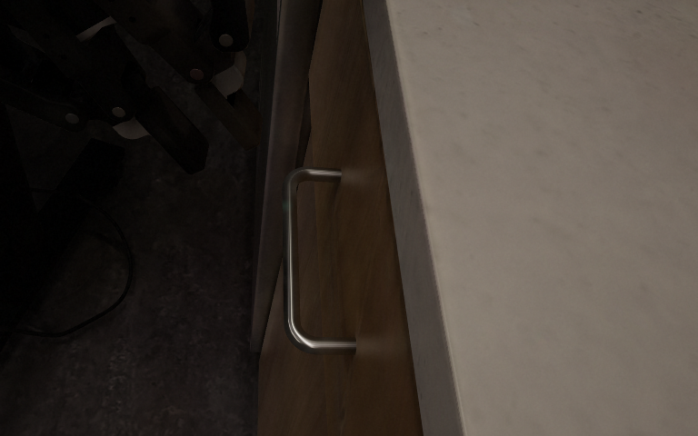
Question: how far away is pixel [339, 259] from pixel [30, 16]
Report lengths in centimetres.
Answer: 18.1

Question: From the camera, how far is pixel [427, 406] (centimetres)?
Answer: 16.8

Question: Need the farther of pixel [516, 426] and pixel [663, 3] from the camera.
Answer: pixel [663, 3]

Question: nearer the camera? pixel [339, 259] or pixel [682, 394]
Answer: pixel [682, 394]

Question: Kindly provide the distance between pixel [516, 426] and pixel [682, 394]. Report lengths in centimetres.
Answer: 5.1

